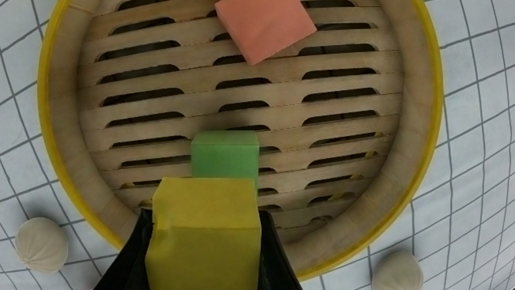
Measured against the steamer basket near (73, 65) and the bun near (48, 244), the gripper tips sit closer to the steamer basket.
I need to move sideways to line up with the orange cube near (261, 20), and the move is 0.02m right.
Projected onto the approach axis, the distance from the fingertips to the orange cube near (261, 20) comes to 0.07m.
